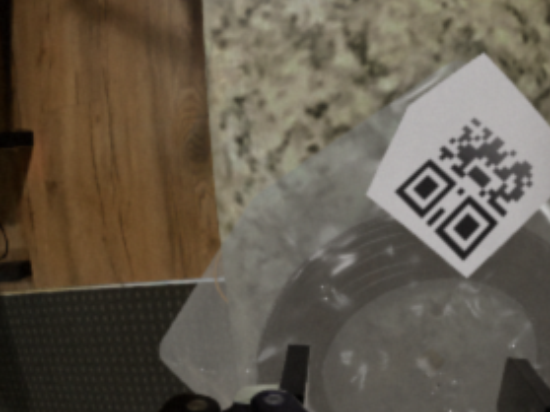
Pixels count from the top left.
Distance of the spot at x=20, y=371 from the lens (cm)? 121 centimetres
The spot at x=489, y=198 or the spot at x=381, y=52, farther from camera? the spot at x=381, y=52
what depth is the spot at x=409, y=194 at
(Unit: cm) 14 centimetres
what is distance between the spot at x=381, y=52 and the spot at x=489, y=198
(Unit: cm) 7 centimetres
